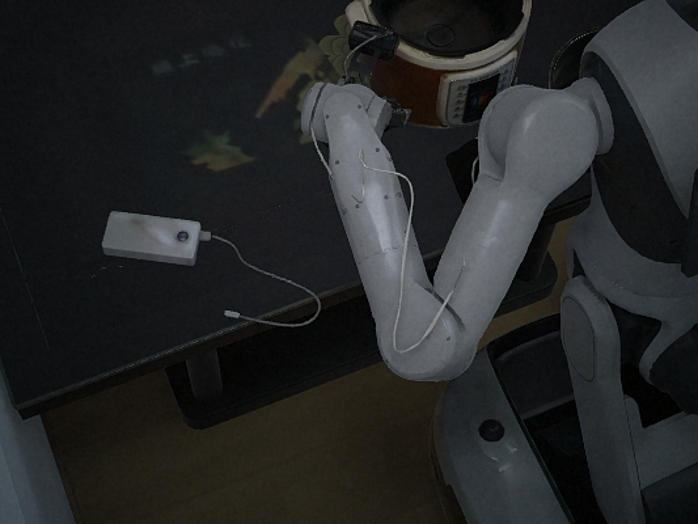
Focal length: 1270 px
Please report the distance between the lens and the white power bank cable seen at (228, 312).
(A) 2.00 m (B) 1.08 m
=> A
Pick the nearer of pixel (656, 229) and pixel (435, 37).
(A) pixel (656, 229) (B) pixel (435, 37)
=> A
How far away from the viewer does pixel (596, 215) sit?
(A) 3.56 m (B) 1.78 m (C) 0.89 m (D) 7.11 m
=> B
